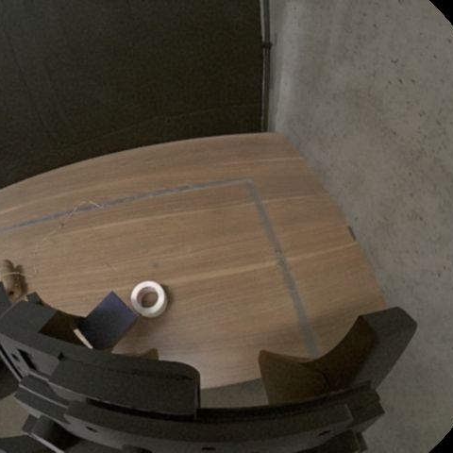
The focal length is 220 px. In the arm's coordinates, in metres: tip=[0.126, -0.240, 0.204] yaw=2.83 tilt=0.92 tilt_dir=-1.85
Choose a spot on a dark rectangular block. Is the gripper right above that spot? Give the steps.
Dark rectangular block: pixel (107, 318)
Going straight down, the gripper lands at: (212, 360)
Gap right in the image: about -0.167 m
Gap up in the image: about 0.048 m
Image right, in the arm's axes = (cos(yaw), sin(yaw)) = (cos(2.83), sin(2.83)) = (-0.952, 0.307)
Image up, in the arm's axes = (-sin(yaw), cos(yaw)) = (-0.307, -0.952)
Move = gap right * image right + gap up * image up = -0.167 * (-0.952, 0.307) + 0.048 * (-0.307, -0.952) = (0.144, -0.097) m
Target = tip + move = (0.126, -0.240) + (0.144, -0.097) = (0.270, -0.337) m
Length of the move = sqrt(0.144^2 + (-0.097)^2) = 0.174 m
Lined up (within 0.02 m)? 0.174 >= 0.02, so no
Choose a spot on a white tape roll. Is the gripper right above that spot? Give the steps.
White tape roll: pixel (145, 286)
Going straight down, the gripper lands at: (212, 360)
Gap right in the image: about -0.129 m
Gap up in the image: about 0.131 m
Image right, in the arm's axes = (cos(yaw), sin(yaw)) = (cos(2.83), sin(2.83)) = (-0.952, 0.307)
Image up, in the arm's axes = (-sin(yaw), cos(yaw)) = (-0.307, -0.952)
Move = gap right * image right + gap up * image up = -0.129 * (-0.952, 0.307) + 0.131 * (-0.307, -0.952) = (0.083, -0.164) m
Target = tip + move = (0.126, -0.240) + (0.083, -0.164) = (0.209, -0.404) m
Length of the move = sqrt(0.083^2 + (-0.164)^2) = 0.184 m
Lined up (within 0.02 m)? 0.184 >= 0.02, so no
